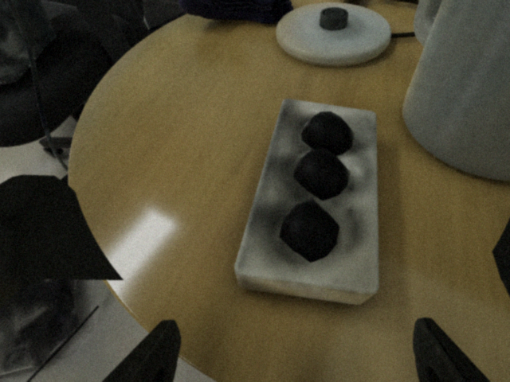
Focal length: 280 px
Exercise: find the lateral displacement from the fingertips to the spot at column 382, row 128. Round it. right by 8 cm
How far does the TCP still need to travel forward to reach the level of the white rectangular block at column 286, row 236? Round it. about 6 cm
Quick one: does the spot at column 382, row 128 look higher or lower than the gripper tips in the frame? higher
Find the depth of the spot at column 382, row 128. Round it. about 26 cm
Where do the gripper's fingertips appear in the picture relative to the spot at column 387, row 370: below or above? above
